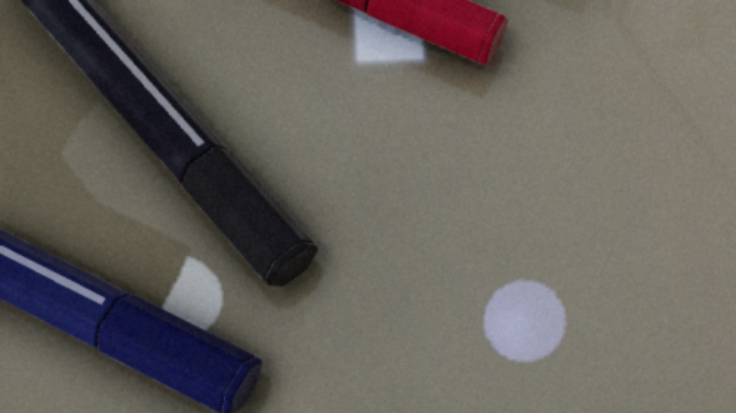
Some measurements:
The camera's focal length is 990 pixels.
Quick one: depth of the black marker at (x=171, y=129)? Reply in plain English.
The z-distance from the camera to the black marker at (x=171, y=129) is 0.182 m.
What's the range from the camera to the black marker cap at (x=261, y=242)? Reply in plain English.
The black marker cap at (x=261, y=242) appears at a camera distance of 0.175 m.
Can you estimate how far the blue marker cap at (x=187, y=369) is from the black marker cap at (x=261, y=242)? Reply in plain English.
The 3D distance between the black marker cap at (x=261, y=242) and the blue marker cap at (x=187, y=369) comes to 0.026 m.
how long the black marker cap at (x=261, y=242) is? Reply in plain English.
The physical length of the black marker cap at (x=261, y=242) comes to roughly 0.028 m.
For a two-finger grasp, how wide is the blue marker cap at (x=187, y=369)? Reply in plain English.
In reality, the blue marker cap at (x=187, y=369) is 0.011 m wide.
